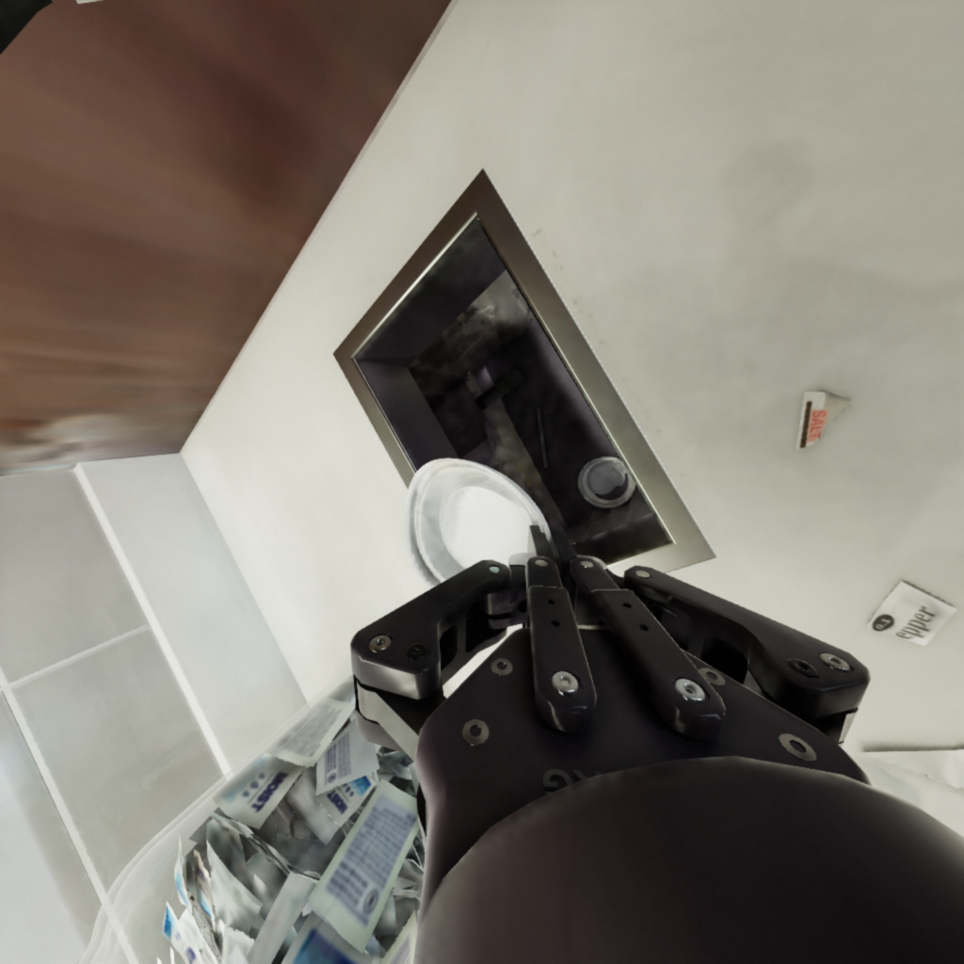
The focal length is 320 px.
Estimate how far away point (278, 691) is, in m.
0.441
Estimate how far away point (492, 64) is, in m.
0.196
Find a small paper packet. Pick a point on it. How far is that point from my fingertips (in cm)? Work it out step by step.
Where the fingertips would meet: pixel (545, 545), depth: about 16.8 cm
Small paper packet: pixel (921, 626), depth: about 16.0 cm
Forward = object depth - fingertip depth = 16.0 - 16.8 = -0.8 cm
Right of the fingertips: about 18.6 cm
Down from the fingertips: about 4.0 cm
Total distance = sqrt(forward^2 + right^2 + down^2) = sqrt((-0.8)^2 + 18.6^2 + 4.0^2) = 19.0 cm
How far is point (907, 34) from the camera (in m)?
0.130
